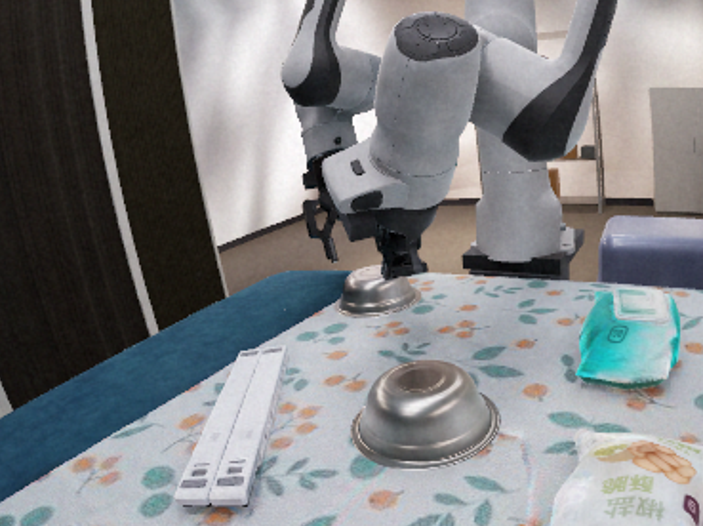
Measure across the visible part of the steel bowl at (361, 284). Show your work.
Real size ≈ 10.5 cm
Edges: (341, 296), (413, 286)
Size in the image = √((413 − 341)² + (296 − 286)²) = 73 px
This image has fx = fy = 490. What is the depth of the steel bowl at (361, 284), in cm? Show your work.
Distance = focal length × real size ÷ size in the image = 490 × 10.5 ÷ 73 = 70.5 cm
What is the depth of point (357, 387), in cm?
49.2
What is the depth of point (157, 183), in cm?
136.2
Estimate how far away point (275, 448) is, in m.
0.409
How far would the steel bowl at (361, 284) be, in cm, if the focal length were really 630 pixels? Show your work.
Distance = focal length × real size ÷ size in the image = 630 × 10.5 ÷ 73 = 90.6 cm
